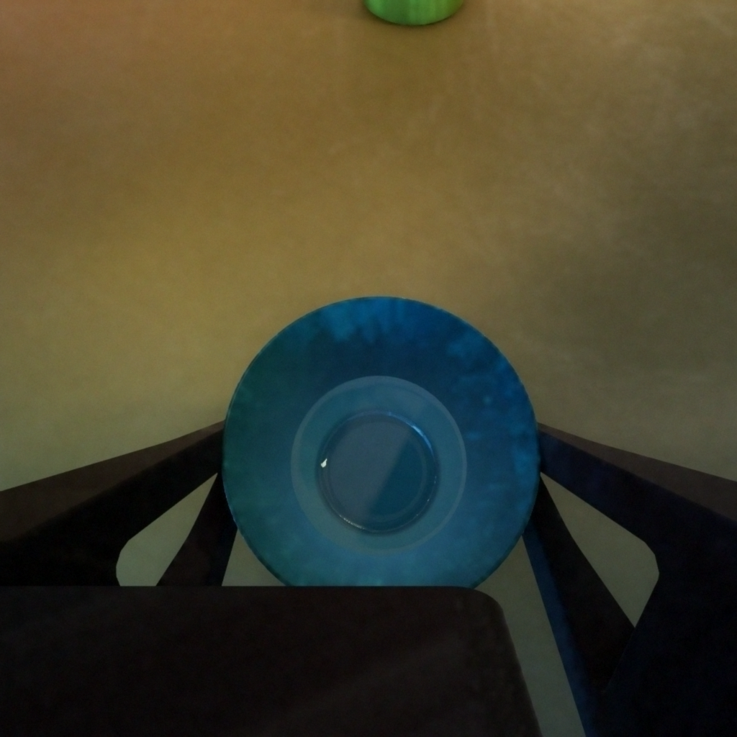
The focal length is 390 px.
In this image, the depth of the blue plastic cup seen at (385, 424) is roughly 0.138 metres.
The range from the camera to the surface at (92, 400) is 0.183 metres.
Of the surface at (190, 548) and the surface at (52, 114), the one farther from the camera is the surface at (52, 114).
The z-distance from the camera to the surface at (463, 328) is 0.105 metres.
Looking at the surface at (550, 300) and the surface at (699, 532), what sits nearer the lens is the surface at (699, 532).
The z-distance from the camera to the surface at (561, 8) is 0.282 metres.
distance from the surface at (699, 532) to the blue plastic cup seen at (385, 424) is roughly 0.095 metres
